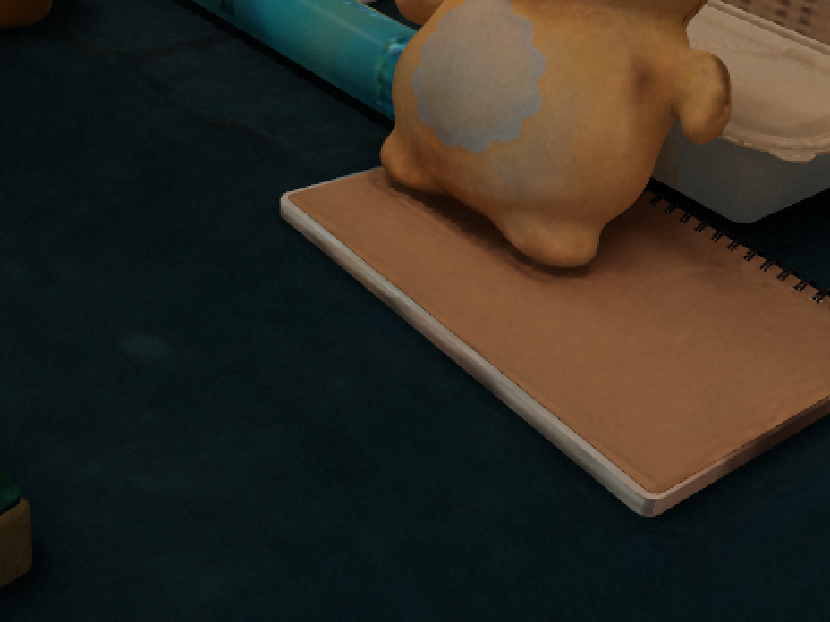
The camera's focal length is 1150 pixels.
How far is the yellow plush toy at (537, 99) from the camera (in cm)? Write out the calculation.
Real size ≈ 13.7 cm
Endpoints: (392, 96), (731, 103)
Apparent size = √((731 - 392)² + (103 - 96)²) = 339 px
Depth = focal length · real size / apparent size = 1150 · 13.7 / 339 = 46.5 cm
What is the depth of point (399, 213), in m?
0.48
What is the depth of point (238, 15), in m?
0.62
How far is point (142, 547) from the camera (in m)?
0.33
